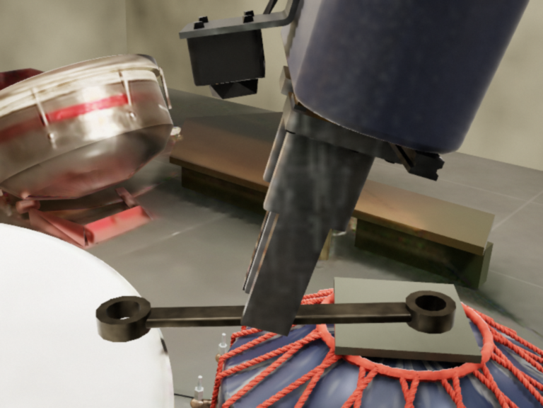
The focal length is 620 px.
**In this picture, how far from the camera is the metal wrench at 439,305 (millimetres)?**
253 mm

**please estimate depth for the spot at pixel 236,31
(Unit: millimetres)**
195 mm

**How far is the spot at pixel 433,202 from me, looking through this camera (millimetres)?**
1531 mm

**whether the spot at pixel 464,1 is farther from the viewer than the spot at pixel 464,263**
no

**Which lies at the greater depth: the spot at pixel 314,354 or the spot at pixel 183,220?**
the spot at pixel 183,220

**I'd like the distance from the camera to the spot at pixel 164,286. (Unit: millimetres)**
1390 mm

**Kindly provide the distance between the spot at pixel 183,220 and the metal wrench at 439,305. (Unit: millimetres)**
1532 mm

